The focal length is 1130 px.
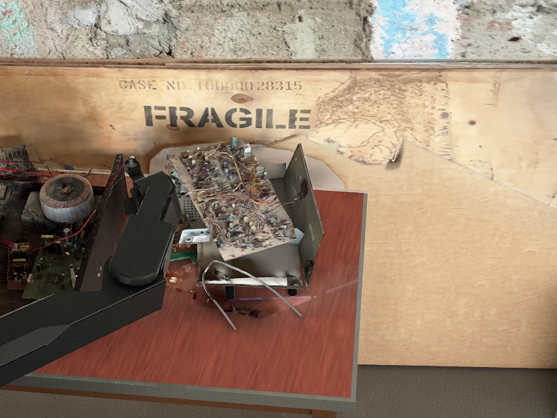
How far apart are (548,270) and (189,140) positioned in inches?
38.29

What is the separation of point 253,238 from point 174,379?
1.057 ft

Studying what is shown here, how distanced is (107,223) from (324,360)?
0.508 m

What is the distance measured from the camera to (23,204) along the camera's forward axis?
241.1cm

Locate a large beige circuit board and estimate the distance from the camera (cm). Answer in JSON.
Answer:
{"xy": [228, 181], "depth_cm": 235.1}

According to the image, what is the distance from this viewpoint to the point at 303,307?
88.43 inches

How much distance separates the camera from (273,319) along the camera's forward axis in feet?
7.294

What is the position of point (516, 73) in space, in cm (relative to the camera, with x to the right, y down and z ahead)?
(52.1, -29.7, 248.2)

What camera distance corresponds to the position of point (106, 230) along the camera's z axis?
2246mm

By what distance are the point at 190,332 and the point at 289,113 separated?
0.609 meters

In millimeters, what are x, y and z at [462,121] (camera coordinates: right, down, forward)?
(417, -199, 2565)

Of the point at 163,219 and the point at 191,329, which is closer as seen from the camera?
the point at 163,219

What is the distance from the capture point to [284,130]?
2.585 m

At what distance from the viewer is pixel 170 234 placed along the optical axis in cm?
194.9

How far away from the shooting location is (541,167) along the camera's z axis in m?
2.647

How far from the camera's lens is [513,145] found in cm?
260.8

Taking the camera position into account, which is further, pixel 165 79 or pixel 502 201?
pixel 502 201

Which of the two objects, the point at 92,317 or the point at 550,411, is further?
the point at 550,411
